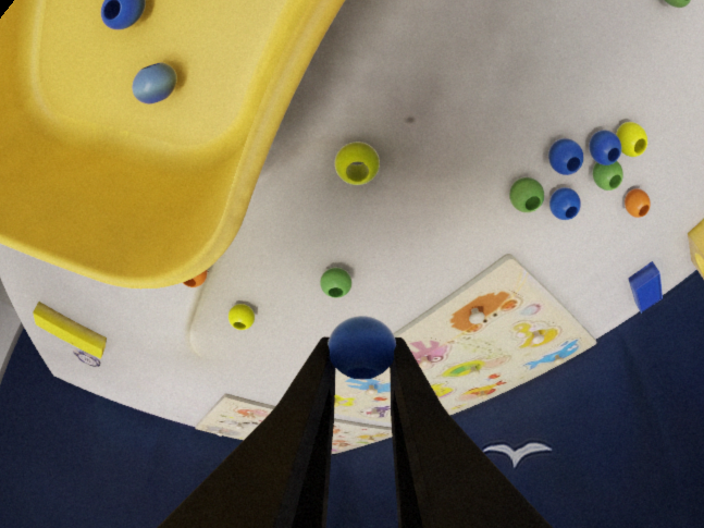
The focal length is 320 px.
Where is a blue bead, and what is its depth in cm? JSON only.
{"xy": [355, 358], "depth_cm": 7.8}
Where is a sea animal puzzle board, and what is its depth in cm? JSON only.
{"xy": [496, 342], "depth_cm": 26.5}
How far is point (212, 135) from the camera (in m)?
0.116
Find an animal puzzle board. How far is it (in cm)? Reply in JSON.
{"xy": [212, 415], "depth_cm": 39.8}
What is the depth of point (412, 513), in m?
0.069
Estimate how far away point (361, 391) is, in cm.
33.0
